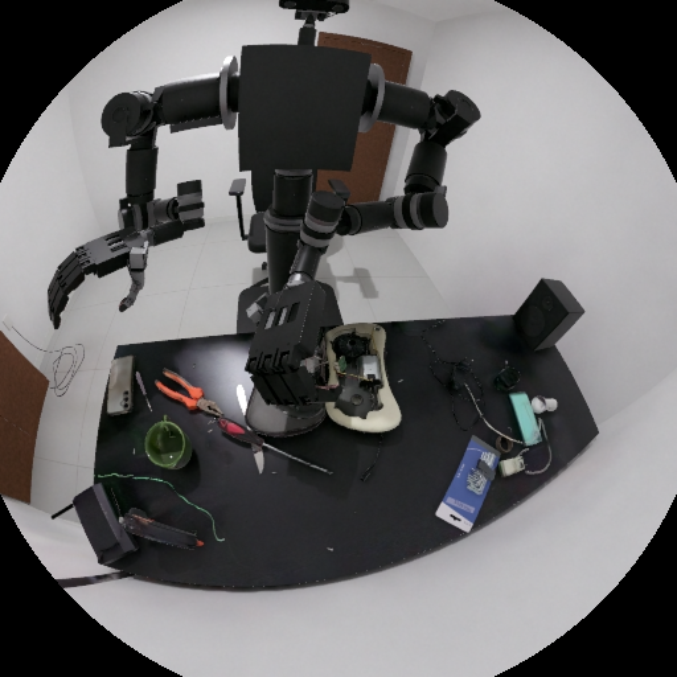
(1) So is the black gearbox housing at pixel (347, 397) further from the camera than 0.8 m, would you say?
Solution: No.
(2) Depth to the black box at pixel (107, 512), please. No need to be exact.
Solution: 0.29 m.
(3) Distance of the phone at pixel (124, 402) from camera < 0.2 m?
Solution: No.
(4) Distance, the surface at (208, 398) to the black box at pixel (107, 512)? No need to be exact.
Solution: 0.38 m.
(5) Where along the depth axis is the black glue gun at pixel (150, 526), counting from the camera? No need to be exact.
Solution: 0.26 m.
(6) Distance from camera: which is greater, the surface at (403, 302) or the surface at (483, 206)?
Solution: The surface at (403, 302).
(7) How far from the black loudspeaker at pixel (545, 319) is the surface at (119, 336)? No need to be exact.
Solution: 2.55 m.
(8) Which of the black loudspeaker at pixel (545, 319) and the blue package at pixel (472, 472) is at the front, depth-wise?
Solution: The blue package.
